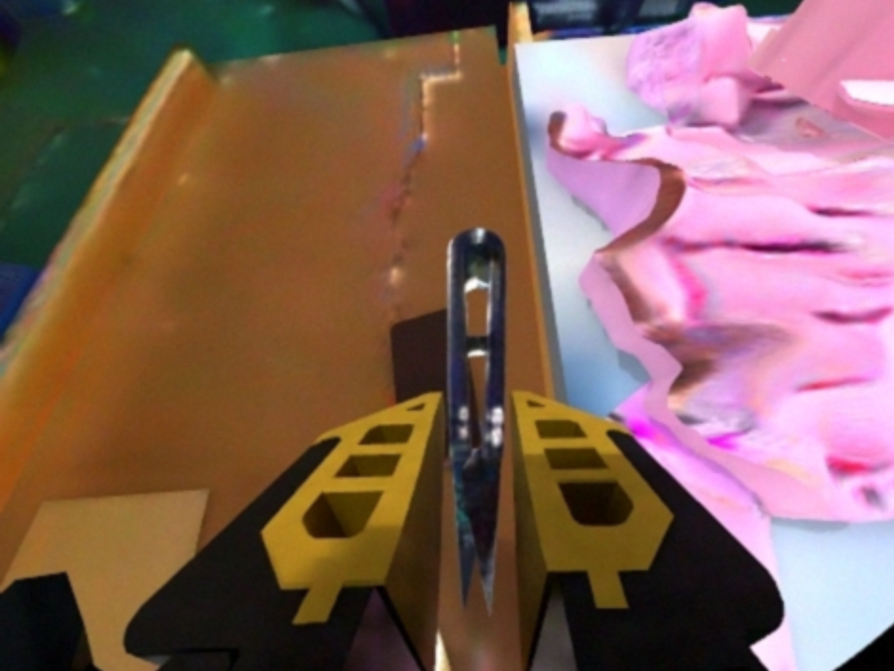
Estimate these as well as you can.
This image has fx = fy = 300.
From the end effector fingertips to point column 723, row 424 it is 5.5 inches.
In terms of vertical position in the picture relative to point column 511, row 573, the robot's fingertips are further up.
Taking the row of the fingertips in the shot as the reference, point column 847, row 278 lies above it.
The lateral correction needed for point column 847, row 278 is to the right.
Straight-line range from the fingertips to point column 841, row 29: 13.4 inches.
